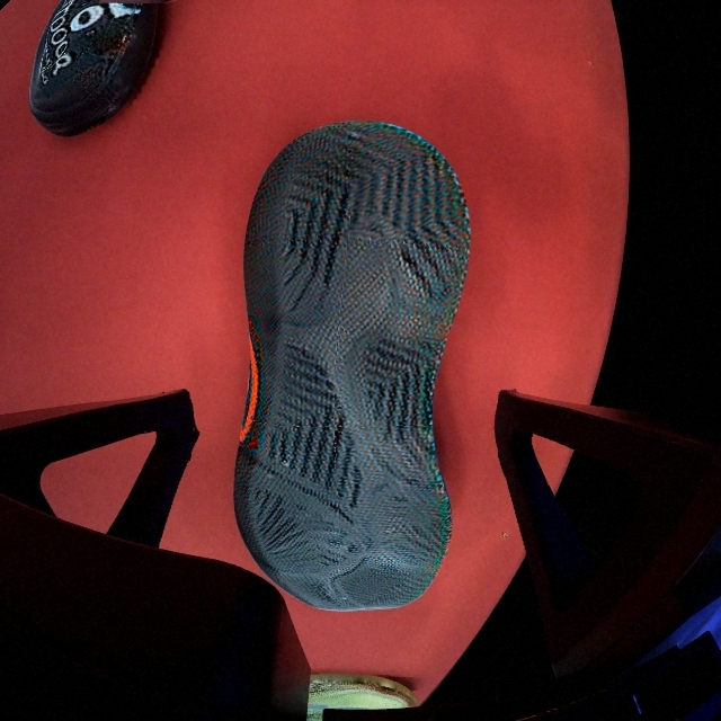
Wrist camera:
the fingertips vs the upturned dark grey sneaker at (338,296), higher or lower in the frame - lower
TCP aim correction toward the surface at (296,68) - 28 millimetres left / 143 millimetres up
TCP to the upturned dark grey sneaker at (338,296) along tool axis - 43 millimetres
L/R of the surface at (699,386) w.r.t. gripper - right
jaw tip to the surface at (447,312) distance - 63 millimetres
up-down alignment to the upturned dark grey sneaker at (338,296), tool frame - 24 millimetres up
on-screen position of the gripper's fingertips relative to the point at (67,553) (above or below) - above
